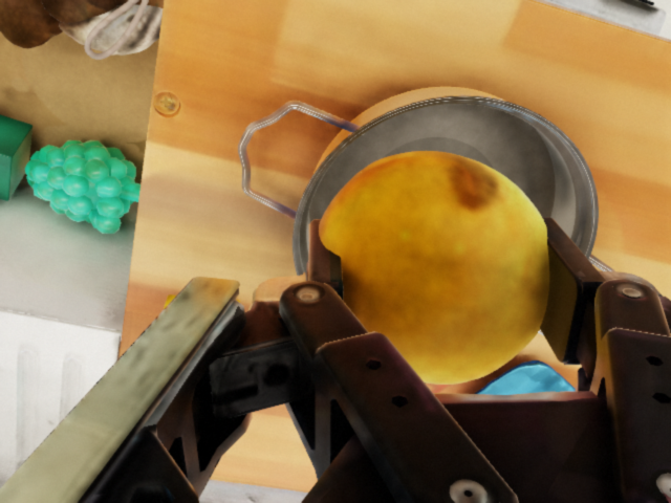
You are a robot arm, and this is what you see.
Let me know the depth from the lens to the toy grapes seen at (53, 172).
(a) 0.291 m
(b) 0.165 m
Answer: a
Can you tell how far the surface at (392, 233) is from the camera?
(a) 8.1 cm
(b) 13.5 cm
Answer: b
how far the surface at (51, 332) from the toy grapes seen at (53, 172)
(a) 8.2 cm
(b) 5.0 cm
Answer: a
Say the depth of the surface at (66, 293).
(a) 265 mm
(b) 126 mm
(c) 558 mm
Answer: a
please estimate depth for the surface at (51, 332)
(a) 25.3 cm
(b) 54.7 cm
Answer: a
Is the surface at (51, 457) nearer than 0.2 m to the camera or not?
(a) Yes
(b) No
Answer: a
